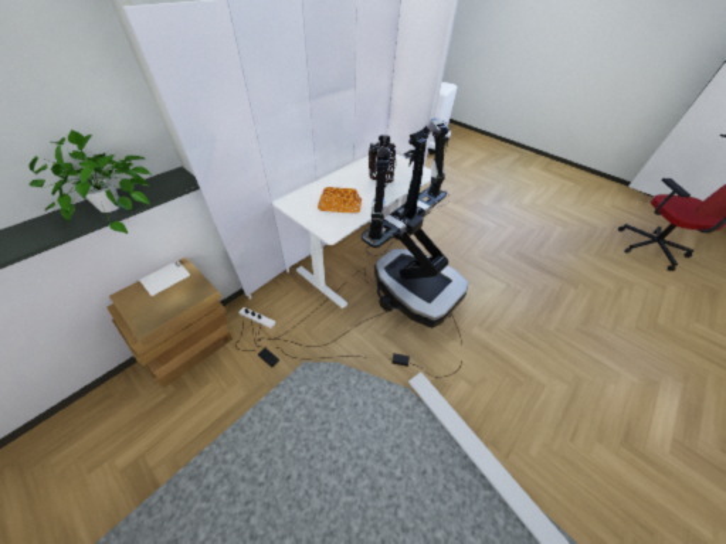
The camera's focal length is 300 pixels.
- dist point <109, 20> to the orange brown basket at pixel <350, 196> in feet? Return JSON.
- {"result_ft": 4.5}
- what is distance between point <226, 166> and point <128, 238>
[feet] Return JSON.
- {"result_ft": 2.1}
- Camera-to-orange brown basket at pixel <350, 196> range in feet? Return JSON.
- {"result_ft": 6.7}
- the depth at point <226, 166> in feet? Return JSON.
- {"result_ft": 5.6}
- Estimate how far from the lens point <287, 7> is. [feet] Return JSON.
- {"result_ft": 5.0}
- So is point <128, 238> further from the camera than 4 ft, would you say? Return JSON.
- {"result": true}
